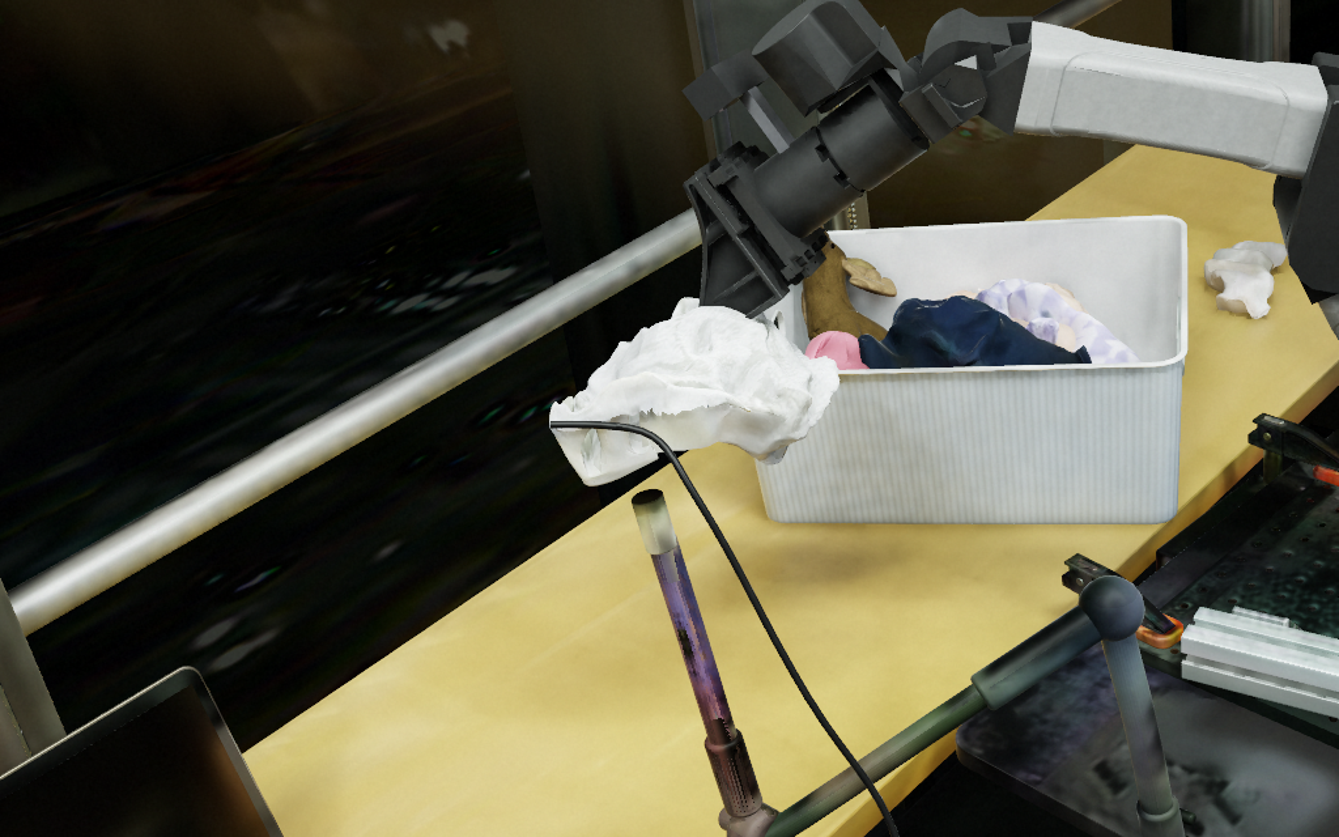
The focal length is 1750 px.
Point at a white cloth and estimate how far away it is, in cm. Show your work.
Position in the image: (670, 375)
Edges: (684, 449), (712, 306)
Size in pixels = √((712 − 684)² + (449 − 306)²) = 146 px
True size ≈ 10.0 cm
Distance from the camera = focal length × true size ÷ size in pixels = 1750 × 10.0 ÷ 146 = 119.9 cm
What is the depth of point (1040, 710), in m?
1.283
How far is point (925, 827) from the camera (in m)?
2.282
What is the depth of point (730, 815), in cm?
101.9
